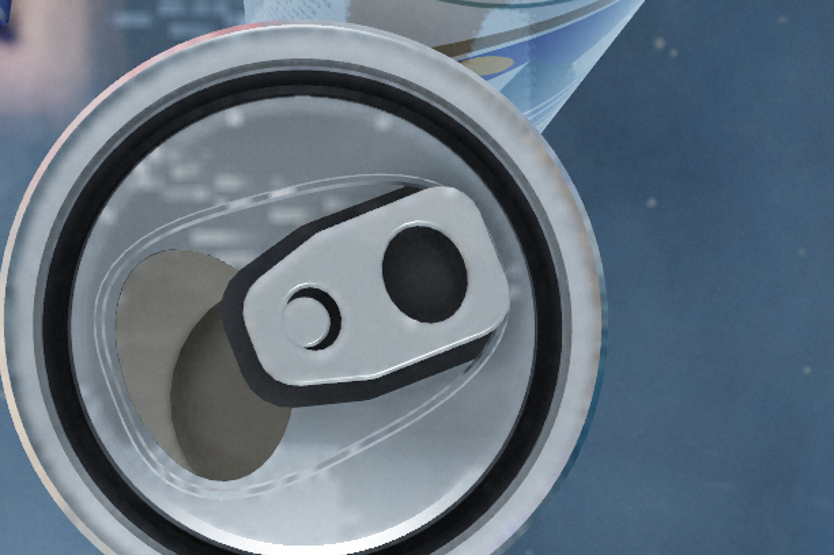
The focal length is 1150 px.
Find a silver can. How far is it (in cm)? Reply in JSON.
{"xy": [248, 426], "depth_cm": 21.8}
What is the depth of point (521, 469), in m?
0.10
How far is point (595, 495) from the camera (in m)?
0.23
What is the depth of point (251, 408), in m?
0.22
